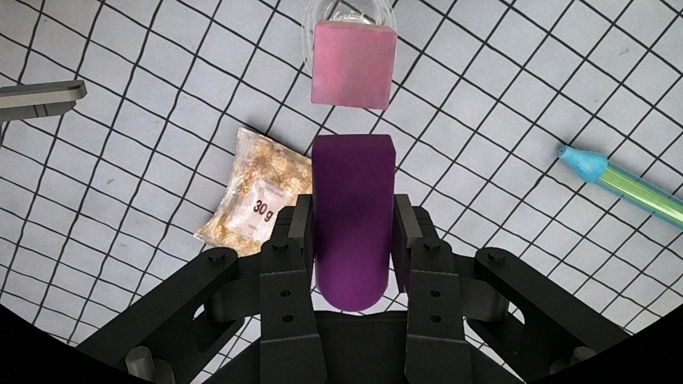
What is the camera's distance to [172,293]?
0.114m

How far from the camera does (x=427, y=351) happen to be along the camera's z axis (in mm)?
85

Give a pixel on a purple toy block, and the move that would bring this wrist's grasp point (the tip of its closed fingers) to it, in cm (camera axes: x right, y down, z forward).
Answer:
[340, 198], offset (-0.5, -1.0, -2.7)

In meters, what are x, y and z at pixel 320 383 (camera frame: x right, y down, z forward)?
(-0.004, 0.034, 0.079)

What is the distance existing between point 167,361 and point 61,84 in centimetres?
17.5

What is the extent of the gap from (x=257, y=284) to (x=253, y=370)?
0.132 feet

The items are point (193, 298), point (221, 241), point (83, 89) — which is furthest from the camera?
point (221, 241)

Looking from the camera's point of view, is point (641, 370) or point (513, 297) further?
point (513, 297)

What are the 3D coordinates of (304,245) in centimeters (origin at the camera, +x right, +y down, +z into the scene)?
(-1.2, 1.7, 14.3)

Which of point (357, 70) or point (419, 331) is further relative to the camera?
point (357, 70)

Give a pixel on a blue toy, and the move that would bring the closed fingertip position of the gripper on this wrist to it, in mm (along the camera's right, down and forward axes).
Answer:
[659, 201], offset (333, -2, 294)

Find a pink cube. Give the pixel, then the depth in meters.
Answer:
[364,55], 0.189 meters

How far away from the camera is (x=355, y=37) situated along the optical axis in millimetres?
186

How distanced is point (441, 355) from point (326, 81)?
137mm

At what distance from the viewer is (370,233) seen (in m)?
0.152

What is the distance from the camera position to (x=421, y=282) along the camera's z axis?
110mm

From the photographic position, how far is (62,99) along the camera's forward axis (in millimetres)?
211

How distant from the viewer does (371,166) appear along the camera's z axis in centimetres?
15.1

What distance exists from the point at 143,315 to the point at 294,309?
0.037m

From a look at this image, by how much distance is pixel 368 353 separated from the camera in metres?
0.096
